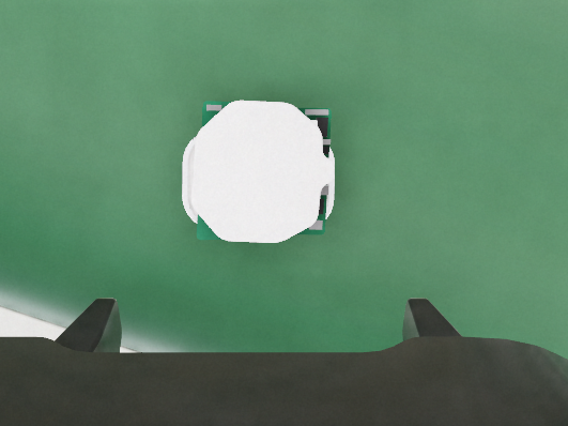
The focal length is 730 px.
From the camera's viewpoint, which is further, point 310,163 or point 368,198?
point 368,198

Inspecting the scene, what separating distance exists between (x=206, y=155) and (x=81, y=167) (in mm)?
71

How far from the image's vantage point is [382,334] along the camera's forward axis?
0.250 metres

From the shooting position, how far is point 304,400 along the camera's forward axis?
3.4 centimetres

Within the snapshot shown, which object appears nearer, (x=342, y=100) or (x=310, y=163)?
(x=310, y=163)

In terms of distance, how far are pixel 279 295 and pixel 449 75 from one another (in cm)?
9.4

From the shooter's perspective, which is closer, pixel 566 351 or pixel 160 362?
pixel 160 362

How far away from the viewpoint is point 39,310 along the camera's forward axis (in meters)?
0.245

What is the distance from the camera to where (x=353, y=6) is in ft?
0.808

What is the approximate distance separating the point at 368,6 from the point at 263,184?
3.50 inches

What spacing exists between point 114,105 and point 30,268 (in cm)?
6.2

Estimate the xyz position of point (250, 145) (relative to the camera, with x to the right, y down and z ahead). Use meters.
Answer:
(-0.009, -0.018, 0.192)

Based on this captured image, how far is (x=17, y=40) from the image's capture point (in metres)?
0.242

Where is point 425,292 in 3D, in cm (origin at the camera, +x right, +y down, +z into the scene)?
(4.8, 2.7, 25.0)

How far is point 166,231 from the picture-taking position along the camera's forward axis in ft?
0.807

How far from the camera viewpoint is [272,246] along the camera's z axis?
0.247m

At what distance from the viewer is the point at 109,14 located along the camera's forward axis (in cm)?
24.3
